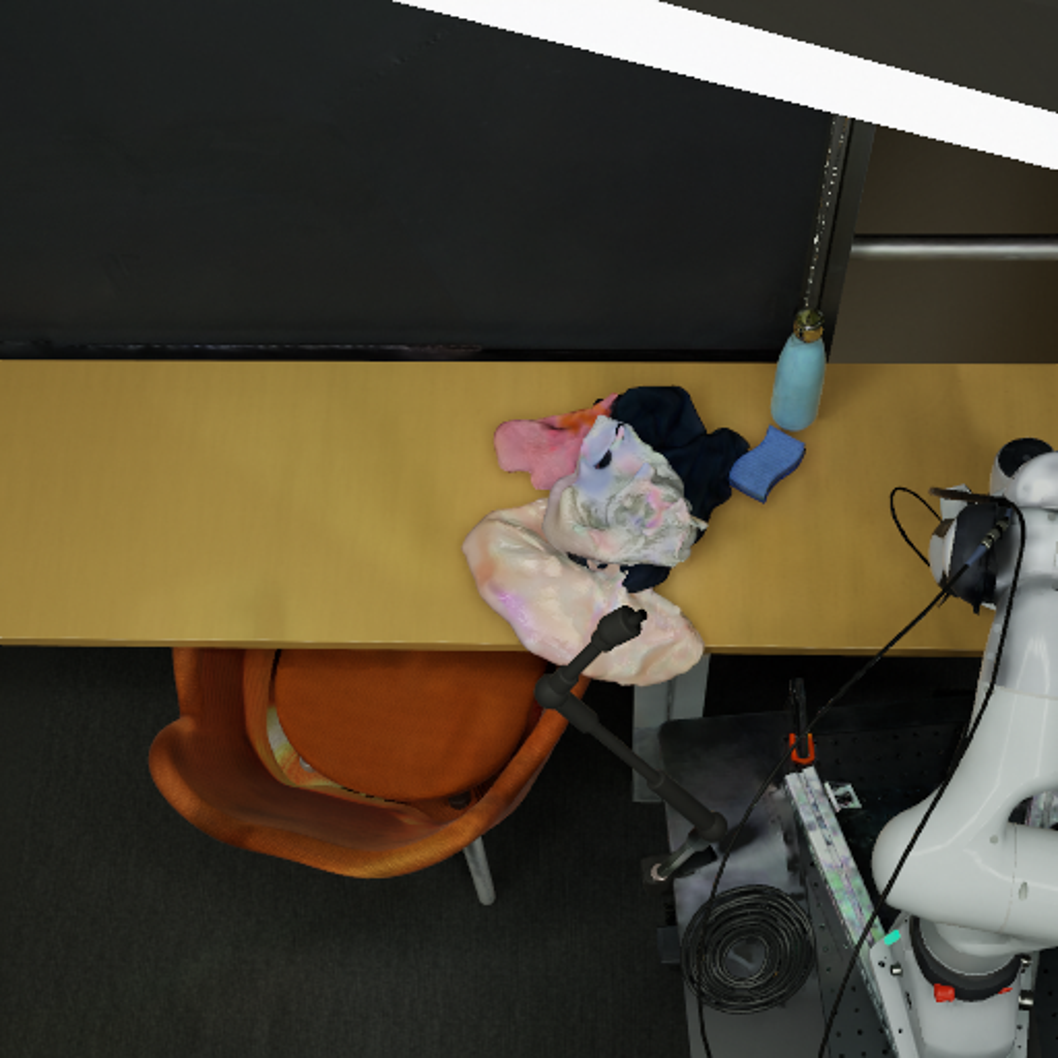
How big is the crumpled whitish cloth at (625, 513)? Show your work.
Actual size ≈ 18.1 cm
Edge pixels: (593, 563), (663, 455)
Size in pixels = √((663 - 593)² + (563 - 455)²) = 129 px
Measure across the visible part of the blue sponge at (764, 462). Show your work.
Actual size ≈ 6.1 cm
Edge pixels: (752, 450), (782, 479)
Size in pixels = √((782 - 752)² + (479 - 450)²) = 42 px
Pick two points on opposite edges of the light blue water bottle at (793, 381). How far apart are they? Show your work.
Actual size ≈ 6.8 cm
Edge pixels: (775, 378), (822, 388)
Size in pixels = √((822 - 775)² + (388 - 378)²) = 48 px
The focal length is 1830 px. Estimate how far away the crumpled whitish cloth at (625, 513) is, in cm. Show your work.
Distance = focal length · actual size / size in pixels = 1830 · 18.1 / 129 = 256.8 cm
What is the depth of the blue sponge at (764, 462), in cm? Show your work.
Distance = focal length · actual size / size in pixels = 1830 · 6.1 / 42 = 265.8 cm
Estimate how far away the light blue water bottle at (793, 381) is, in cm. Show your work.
Distance = focal length · actual size / size in pixels = 1830 · 6.8 / 48 = 259.2 cm
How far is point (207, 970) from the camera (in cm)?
313.3
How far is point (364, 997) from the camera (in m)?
3.102
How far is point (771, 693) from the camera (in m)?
3.303
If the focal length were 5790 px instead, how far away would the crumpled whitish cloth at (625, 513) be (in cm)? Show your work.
Distance = focal length · actual size / size in pixels = 5790 · 18.1 / 129 = 812.4 cm
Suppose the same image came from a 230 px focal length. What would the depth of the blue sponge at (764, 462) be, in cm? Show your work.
Distance = focal length · actual size / size in pixels = 230 · 6.1 / 42 = 33.4 cm
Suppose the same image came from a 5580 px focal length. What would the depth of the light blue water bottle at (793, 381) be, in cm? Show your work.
Distance = focal length · actual size / size in pixels = 5580 · 6.8 / 48 = 790.5 cm
